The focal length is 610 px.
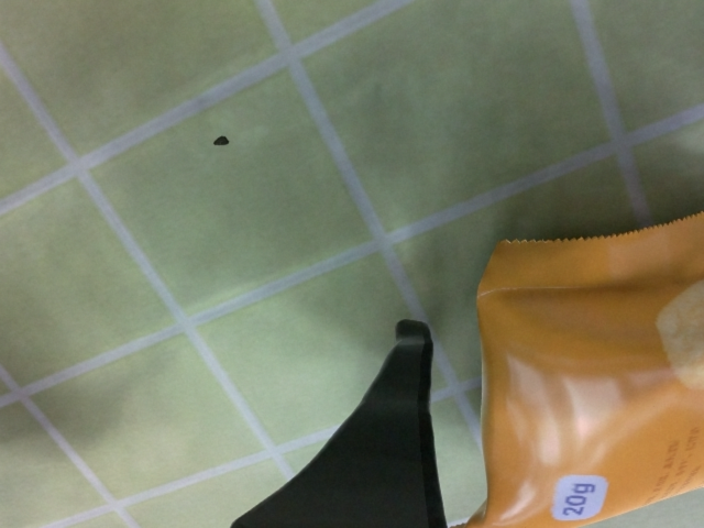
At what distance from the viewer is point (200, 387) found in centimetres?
14.1

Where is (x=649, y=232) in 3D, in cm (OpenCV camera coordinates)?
(4.6, -0.5, 9.4)

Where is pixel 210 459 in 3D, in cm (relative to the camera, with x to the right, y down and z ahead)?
(-3.5, 4.8, 15.0)

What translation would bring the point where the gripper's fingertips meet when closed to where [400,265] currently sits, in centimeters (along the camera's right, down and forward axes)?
(-4.5, -1.8, 0.4)

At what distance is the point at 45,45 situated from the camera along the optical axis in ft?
0.358

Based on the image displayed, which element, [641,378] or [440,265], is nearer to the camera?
[641,378]

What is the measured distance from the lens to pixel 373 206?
119 mm

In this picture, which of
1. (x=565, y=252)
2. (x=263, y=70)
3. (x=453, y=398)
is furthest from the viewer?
(x=453, y=398)

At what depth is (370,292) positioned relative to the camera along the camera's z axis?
0.127 metres

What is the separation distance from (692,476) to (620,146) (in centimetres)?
5.9

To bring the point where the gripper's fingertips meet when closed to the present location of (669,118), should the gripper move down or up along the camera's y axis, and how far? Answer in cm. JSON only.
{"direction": "up", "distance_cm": 4.5}

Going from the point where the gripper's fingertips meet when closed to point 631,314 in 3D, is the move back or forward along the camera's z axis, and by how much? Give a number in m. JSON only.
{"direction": "back", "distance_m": 0.027}

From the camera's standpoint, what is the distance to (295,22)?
0.344 ft

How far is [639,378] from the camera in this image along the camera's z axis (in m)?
0.093

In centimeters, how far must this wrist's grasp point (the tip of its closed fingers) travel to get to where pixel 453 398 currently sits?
3.8

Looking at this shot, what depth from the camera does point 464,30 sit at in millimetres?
104

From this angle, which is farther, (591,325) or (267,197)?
(267,197)

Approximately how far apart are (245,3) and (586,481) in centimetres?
9.9

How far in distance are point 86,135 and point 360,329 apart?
6.7cm

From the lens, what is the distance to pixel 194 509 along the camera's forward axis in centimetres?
15.9

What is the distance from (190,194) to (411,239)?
1.75 inches

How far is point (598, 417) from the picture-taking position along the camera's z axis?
95mm

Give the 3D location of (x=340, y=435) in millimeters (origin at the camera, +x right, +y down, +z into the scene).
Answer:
(-1, 22, 77)

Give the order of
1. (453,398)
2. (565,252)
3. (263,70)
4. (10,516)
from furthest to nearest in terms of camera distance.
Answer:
1. (10,516)
2. (453,398)
3. (263,70)
4. (565,252)

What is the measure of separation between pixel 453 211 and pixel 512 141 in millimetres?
17
